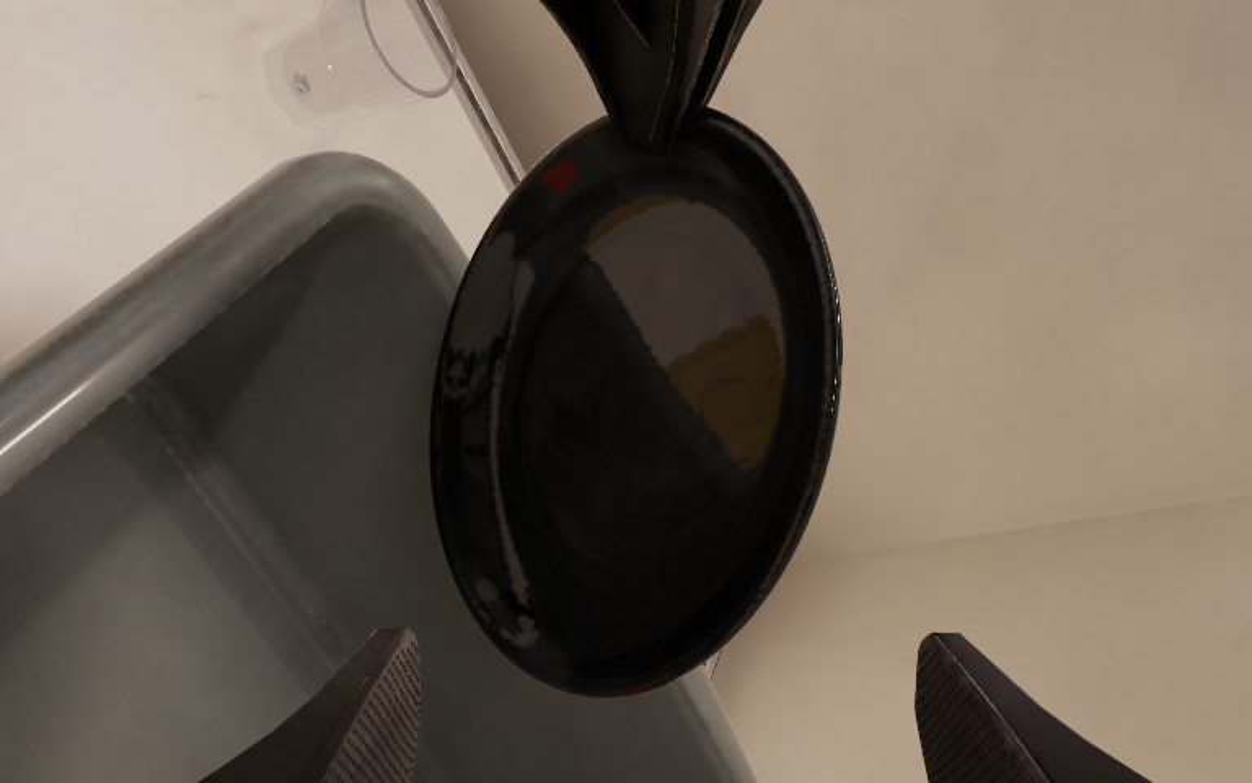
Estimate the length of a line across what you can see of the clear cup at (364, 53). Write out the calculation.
True size ≈ 9.1 cm
Opposite edges: (267, 83), (451, 27)
Size in the image = √((451 - 267)² + (83 - 27)²) = 192 px
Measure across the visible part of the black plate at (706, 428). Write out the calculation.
True size ≈ 15.0 cm
Opposite edges: (577, 694), (695, 104)
Size in the image = √((695 - 577)² + (694 - 104)²) = 602 px
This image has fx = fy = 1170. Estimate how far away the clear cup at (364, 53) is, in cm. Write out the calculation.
Depth = focal length × true size / size in the image = 1170 × 9.1 / 192 = 55.5 cm
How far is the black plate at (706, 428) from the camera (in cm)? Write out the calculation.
Depth = focal length × true size / size in the image = 1170 × 15.0 / 602 = 29.2 cm
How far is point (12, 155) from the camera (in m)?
0.43
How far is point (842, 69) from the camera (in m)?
0.68
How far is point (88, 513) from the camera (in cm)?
42.6
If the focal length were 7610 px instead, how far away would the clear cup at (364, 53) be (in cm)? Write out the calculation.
Depth = focal length × true size / size in the image = 7610 × 9.1 / 192 = 360.7 cm
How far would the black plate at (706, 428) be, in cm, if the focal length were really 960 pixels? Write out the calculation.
Depth = focal length × true size / size in the image = 960 × 15.0 / 602 = 23.9 cm
